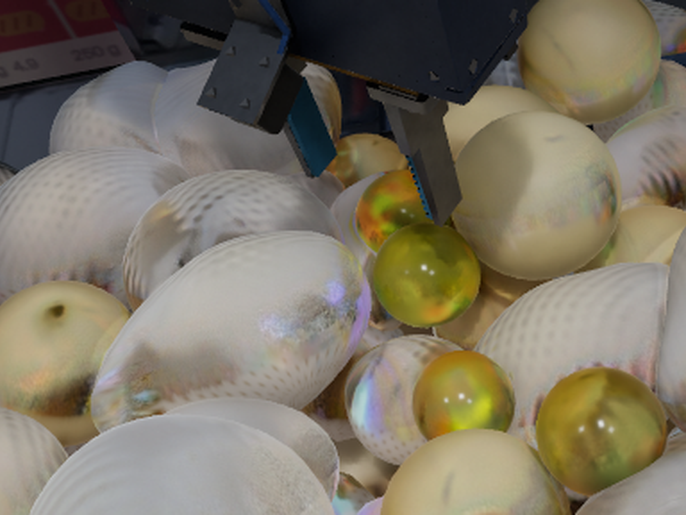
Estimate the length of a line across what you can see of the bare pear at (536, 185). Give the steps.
Physical size ≈ 8.1 cm
Endpoints: (536, 110), (536, 280)
Apparent size = 280 - 110 = 170 px
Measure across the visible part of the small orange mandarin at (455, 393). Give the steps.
Physical size ≈ 4.4 cm
Endpoints: (411, 399), (512, 387)
Apparent size = √((512 - 411)² + (399 - 387)²) = 102 px
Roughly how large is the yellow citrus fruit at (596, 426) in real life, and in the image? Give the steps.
Physical size ≈ 5.2 cm
Endpoints: (539, 455), (657, 397)
Apparent size = √((657 - 539)² + (455 - 397)²) = 131 px
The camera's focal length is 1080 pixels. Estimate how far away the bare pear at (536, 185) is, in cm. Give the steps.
Depth = focal length · physical size / apparent size = 1080 · 8.1 / 170 = 51.5 cm
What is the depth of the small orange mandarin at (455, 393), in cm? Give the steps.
Depth = focal length · physical size / apparent size = 1080 · 4.4 / 102 = 46.6 cm
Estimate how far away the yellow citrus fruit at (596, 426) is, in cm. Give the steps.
Depth = focal length · physical size / apparent size = 1080 · 5.2 / 131 = 42.9 cm
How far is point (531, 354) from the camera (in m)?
0.47
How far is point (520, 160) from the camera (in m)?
0.49
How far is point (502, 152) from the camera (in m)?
0.50
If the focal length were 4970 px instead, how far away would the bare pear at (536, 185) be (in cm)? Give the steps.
Depth = focal length · physical size / apparent size = 4970 · 8.1 / 170 = 236.8 cm
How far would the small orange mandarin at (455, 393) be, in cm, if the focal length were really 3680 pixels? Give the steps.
Depth = focal length · physical size / apparent size = 3680 · 4.4 / 102 = 158.7 cm
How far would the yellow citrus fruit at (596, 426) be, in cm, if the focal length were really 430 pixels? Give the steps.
Depth = focal length · physical size / apparent size = 430 · 5.2 / 131 = 17.1 cm
